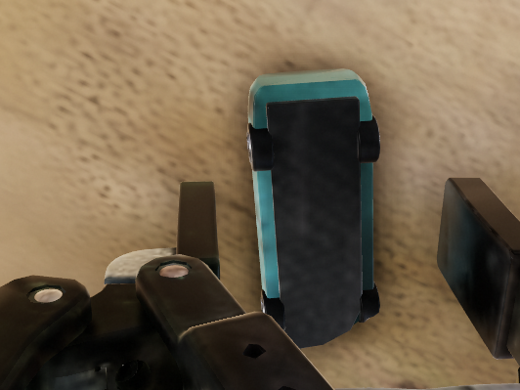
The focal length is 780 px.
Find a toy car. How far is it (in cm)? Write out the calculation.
Location: (295, 202)
Opposite edges: (256, 213), (373, 203)
Span in pixels = √((373 - 256)² + (213 - 203)²) = 117 px
True span ≈ 2.7 cm
Depth = focal length · true span / span in pixels = 780 · 2.7 / 117 = 18.0 cm
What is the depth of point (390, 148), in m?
0.191
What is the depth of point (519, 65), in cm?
18.8
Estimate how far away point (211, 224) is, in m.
0.142
